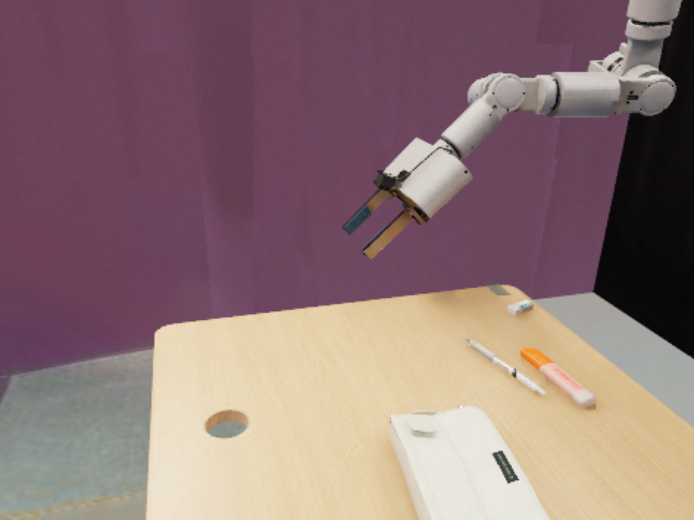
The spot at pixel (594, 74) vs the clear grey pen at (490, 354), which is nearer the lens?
clear grey pen at (490, 354)
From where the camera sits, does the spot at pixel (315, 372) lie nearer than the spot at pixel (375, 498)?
no
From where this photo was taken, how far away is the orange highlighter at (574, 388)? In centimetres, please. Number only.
70.7
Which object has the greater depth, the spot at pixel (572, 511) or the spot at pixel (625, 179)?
spot at pixel (625, 179)
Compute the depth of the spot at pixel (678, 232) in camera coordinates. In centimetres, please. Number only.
199.7
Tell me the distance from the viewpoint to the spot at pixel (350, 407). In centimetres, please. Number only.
68.6
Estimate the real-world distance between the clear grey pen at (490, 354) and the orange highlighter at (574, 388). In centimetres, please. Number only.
11.3
